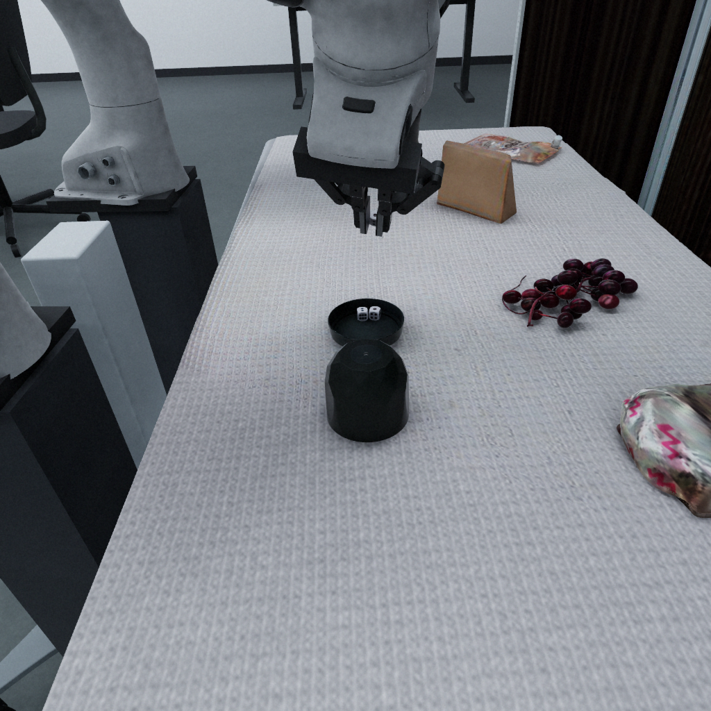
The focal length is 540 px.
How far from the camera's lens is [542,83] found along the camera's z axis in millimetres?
1372

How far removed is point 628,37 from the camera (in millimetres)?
1153

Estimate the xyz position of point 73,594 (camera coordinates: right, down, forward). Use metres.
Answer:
(-0.368, 0.311, 0.699)

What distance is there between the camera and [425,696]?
0.30 metres

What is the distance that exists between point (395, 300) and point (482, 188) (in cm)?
28.0

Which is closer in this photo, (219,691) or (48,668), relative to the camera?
(219,691)

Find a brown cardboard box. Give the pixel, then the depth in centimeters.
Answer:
(471, 177), 79.9 centimeters

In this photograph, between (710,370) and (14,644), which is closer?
(710,370)

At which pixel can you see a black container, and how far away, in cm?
(379, 403), 42.9 cm

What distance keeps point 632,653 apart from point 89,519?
57.8cm

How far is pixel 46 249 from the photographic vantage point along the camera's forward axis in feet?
2.32

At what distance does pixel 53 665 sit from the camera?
96.8 centimetres

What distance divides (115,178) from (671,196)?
1105 mm

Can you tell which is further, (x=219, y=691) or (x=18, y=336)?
(x=18, y=336)

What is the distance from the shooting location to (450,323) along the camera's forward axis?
0.59 m

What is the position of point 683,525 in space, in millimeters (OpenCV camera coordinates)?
(231, 120, 377)

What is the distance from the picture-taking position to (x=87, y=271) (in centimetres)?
71.4

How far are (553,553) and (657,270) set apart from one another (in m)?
0.46

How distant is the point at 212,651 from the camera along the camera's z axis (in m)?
0.32
